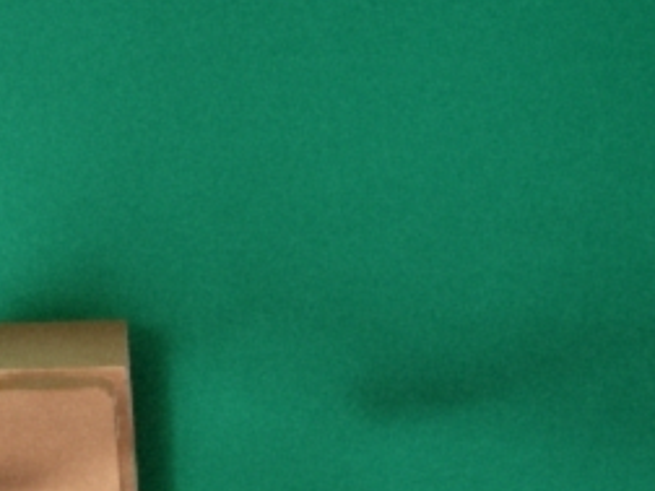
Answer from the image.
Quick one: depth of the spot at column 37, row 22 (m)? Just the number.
0.114
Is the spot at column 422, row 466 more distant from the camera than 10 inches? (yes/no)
No.
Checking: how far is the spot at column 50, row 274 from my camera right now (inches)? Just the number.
5.1
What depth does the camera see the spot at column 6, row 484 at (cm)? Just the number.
13.4
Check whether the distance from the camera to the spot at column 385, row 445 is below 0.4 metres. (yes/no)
Yes.
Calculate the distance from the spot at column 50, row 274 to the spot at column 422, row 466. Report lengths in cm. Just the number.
5.0
